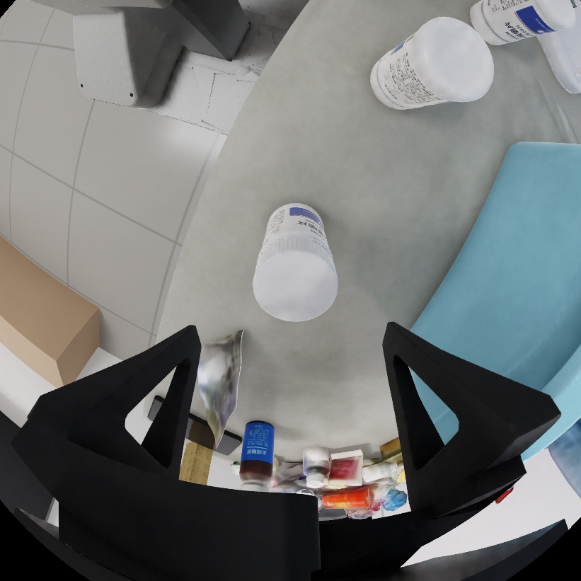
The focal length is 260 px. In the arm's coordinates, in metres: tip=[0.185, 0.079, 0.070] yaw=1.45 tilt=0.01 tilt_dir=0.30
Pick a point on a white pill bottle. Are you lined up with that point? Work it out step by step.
White pill bottle: at (306, 226)
Where the gripper would land: (290, 301)
Gap right in the picture ≈ 0.009 m
Gap up in the picture ≈ 0.028 m
Picture right, in the arm's axes = (cos(yaw), sin(yaw)) = (cos(1.45), sin(1.45)) = (0.121, 0.993)
Picture up, in the arm's axes = (-sin(yaw), cos(yaw)) = (-0.993, 0.121)
Move = gap right · picture right + gap up · picture up = 0.009 · (0.121, 0.993) + 0.028 · (-0.993, 0.121) = (-0.027, 0.012) m
Goal = tip + move = (0.185, 0.079) + (-0.027, 0.012) = (0.158, 0.091) m
Length of the move = √((-0.027)² + 0.012²) = 0.030 m
Lined up (within 0.02 m)? 0.030 ≥ 0.02, so no
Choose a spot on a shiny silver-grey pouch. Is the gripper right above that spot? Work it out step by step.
Shiny silver-grey pouch: at (220, 366)
Where the gripper would land: (290, 301)
Gap right in the picture ≈ -0.080 m
Gap up in the picture ≈ -0.140 m
Picture right, in the arm's axes = (cos(yaw), sin(yaw)) = (cos(1.45), sin(1.45)) = (0.121, 0.993)
Picture up, in the arm's axes = (-sin(yaw), cos(yaw)) = (-0.993, 0.121)
Move = gap right · picture right + gap up · picture up = -0.080 · (0.121, 0.993) + (-0.140) · (-0.993, 0.121) = (0.129, -0.096) m
Goal = tip + move = (0.185, 0.079) + (0.129, -0.096) = (0.314, -0.017) m
Length of the move = √(0.129² + (-0.096)²) = 0.161 m
Lined up (within 0.02 m)? 0.161 ≥ 0.02, so no
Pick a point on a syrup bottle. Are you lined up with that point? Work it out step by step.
Syrup bottle: at (252, 446)
Where the gripper would land: (290, 301)
Gap right in the picture ≈ -0.060 m
Gap up in the picture ≈ -0.287 m
Picture right, in the arm's axes = (cos(yaw), sin(yaw)) = (cos(1.45), sin(1.45)) = (0.121, 0.993)
Picture up, in the arm's axes = (-sin(yaw), cos(yaw)) = (-0.993, 0.121)
Move = gap right · picture right + gap up · picture up = -0.060 · (0.121, 0.993) + (-0.287) · (-0.993, 0.121) = (0.278, -0.094) m
Goal = tip + move = (0.185, 0.079) + (0.278, -0.094) = (0.463, -0.015) m
Length of the move = √(0.278² + (-0.094)²) = 0.293 m
Lined up (within 0.02 m)? 0.293 ≥ 0.02, so no
